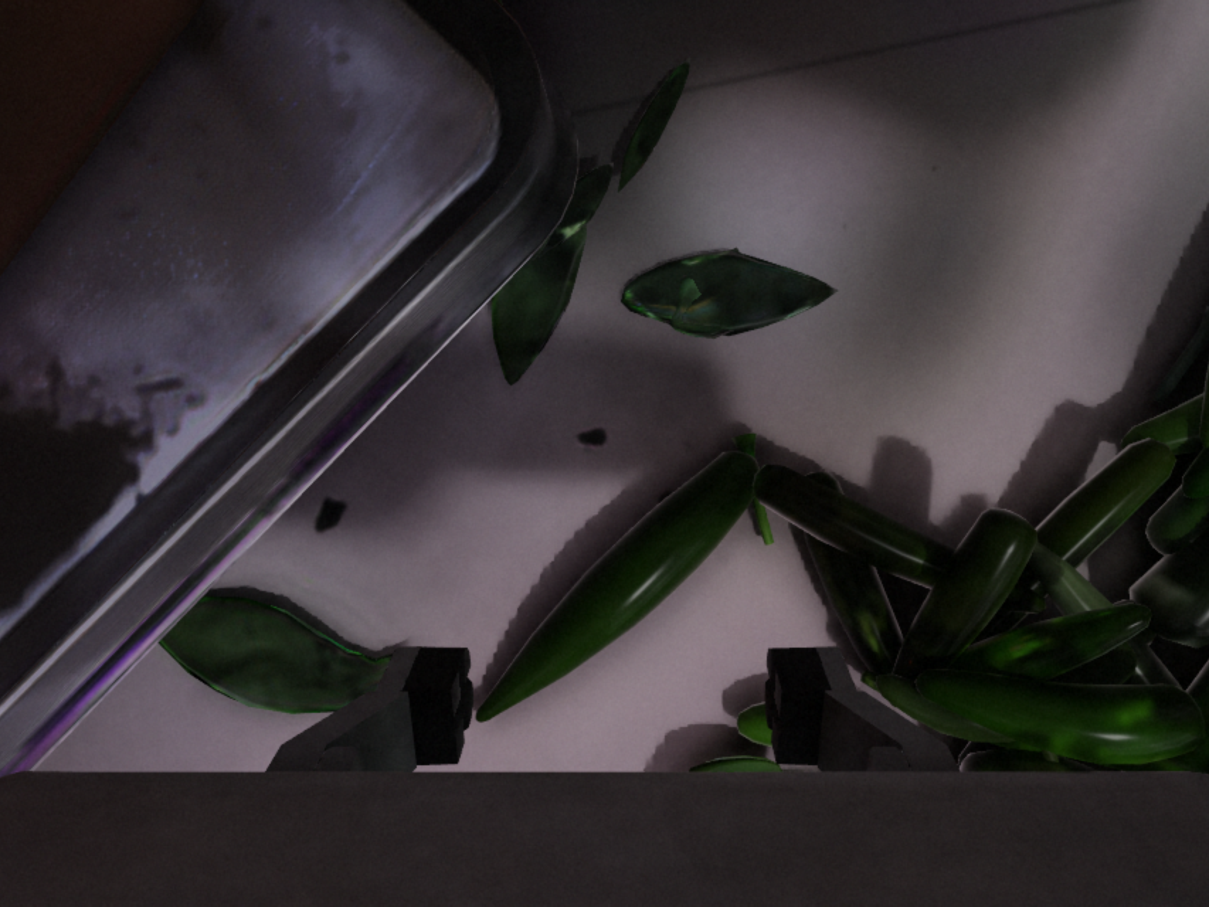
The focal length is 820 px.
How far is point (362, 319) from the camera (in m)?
0.19
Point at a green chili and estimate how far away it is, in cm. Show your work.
Pixel: (669, 554)
Edges: (479, 722), (756, 462)
Span in pixels = sqrt((756 - 479)**2 + (722 - 462)**2) = 380 px
Physical span ~ 12.3 cm
Distance from the camera = focal length * physical span / span in pixels = 820 * 12.3 / 380 = 26.5 cm
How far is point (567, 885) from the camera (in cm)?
10.5
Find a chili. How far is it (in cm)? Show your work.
Pixel: (1087, 707)
Edges: (1057, 753), (1061, 683)
Span in pixels = sqrt((1061 - 1057)**2 + (753 - 683)**2) = 70 px
Physical span ~ 1.9 cm
Distance from the camera = focal length * physical span / span in pixels = 820 * 1.9 / 70 = 22.3 cm
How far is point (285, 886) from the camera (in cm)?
10.5
